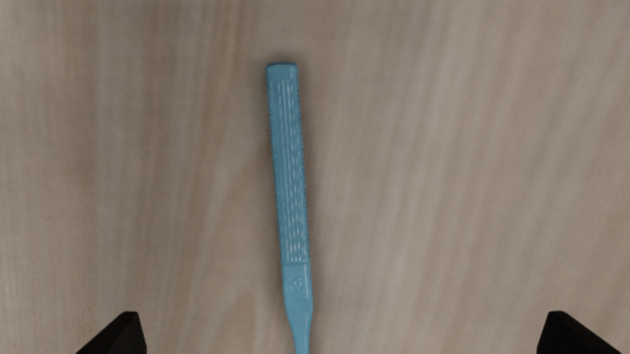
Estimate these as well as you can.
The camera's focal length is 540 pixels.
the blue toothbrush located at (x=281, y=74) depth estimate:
19 centimeters.
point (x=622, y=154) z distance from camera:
21 centimeters.
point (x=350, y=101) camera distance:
20 centimeters.
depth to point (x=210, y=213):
22 centimeters.
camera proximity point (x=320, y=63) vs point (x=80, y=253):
Point (x=320, y=63).
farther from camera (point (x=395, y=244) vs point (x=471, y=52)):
Point (x=395, y=244).
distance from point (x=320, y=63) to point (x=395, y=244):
8 centimeters.
